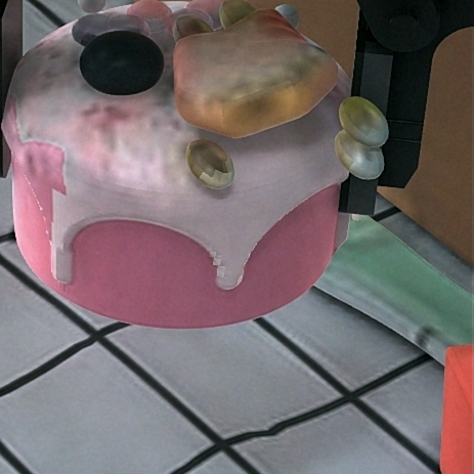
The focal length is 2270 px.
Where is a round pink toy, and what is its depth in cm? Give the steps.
Location: (251, 160)
Edge pixels: (11, 164), (383, 164)
Apparent size = 383 − 11 = 372 px
Real size ≈ 6.9 cm
Distance = focal length × real size ÷ apparent size = 2270 × 6.9 ÷ 372 = 42.1 cm
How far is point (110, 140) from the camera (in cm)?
40.1
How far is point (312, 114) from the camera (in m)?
0.41
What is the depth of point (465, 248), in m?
0.56
